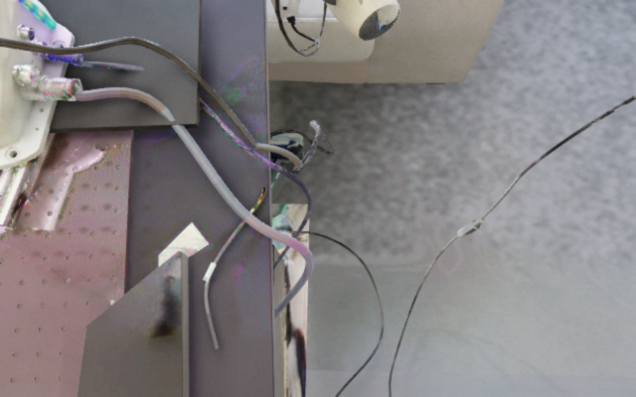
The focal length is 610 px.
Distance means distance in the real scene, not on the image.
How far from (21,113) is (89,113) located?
0.228 feet

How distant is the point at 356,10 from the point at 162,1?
27.4cm

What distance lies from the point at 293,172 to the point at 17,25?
0.329 metres

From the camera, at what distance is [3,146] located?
66.4 centimetres

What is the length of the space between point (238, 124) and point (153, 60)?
0.398ft

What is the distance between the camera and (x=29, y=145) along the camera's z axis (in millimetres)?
667

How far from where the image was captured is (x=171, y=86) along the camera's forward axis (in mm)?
687

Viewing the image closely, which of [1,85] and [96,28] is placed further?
[96,28]

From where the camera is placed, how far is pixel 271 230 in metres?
0.672

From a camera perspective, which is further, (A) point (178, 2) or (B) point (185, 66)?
(A) point (178, 2)

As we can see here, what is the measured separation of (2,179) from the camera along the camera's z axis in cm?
67.3

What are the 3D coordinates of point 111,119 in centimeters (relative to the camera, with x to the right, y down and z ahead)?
(-22.9, -8.8, 68.0)

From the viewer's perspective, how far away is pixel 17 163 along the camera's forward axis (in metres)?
0.666

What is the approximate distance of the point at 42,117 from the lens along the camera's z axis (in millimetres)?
675

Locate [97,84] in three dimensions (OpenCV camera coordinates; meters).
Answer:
(-0.248, -0.128, 0.691)

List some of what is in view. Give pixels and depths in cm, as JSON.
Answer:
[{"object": "thick cable", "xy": [217, 180], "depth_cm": 67.0}]

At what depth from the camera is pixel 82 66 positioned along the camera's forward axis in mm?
697
